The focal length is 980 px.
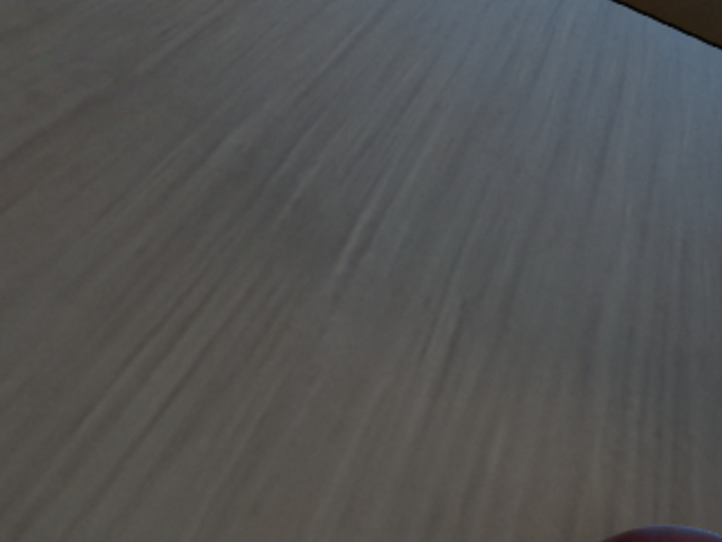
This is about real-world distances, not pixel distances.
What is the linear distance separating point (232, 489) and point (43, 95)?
20.9 centimetres

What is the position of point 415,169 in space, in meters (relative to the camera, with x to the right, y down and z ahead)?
(0.026, -0.048, 0.460)

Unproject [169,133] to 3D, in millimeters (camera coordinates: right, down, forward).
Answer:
(-81, -59, 422)

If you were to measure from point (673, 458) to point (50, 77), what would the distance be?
29.9 cm

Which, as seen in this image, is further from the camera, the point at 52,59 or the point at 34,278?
the point at 52,59

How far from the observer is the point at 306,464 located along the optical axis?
30.4 centimetres

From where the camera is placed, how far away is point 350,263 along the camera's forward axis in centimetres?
38.9

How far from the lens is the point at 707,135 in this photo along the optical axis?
0.60m

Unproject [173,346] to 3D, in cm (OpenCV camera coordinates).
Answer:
(-6.1, 2.4, 32.6)

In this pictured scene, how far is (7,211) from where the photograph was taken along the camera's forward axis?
0.35 m

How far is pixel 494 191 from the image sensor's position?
466 millimetres

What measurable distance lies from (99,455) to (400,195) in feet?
0.65

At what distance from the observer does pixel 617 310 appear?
16.48 inches

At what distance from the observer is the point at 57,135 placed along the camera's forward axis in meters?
0.40

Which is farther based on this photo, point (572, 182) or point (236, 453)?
point (572, 182)

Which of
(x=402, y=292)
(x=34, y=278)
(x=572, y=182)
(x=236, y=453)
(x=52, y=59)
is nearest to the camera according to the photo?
(x=236, y=453)

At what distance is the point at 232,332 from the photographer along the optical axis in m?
0.34

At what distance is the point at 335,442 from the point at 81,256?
0.365 feet

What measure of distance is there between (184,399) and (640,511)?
0.16 metres

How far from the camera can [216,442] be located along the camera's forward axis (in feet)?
0.99

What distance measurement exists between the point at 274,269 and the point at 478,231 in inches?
4.18

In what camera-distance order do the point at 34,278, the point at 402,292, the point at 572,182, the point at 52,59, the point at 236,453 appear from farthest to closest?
the point at 572,182 → the point at 52,59 → the point at 402,292 → the point at 34,278 → the point at 236,453
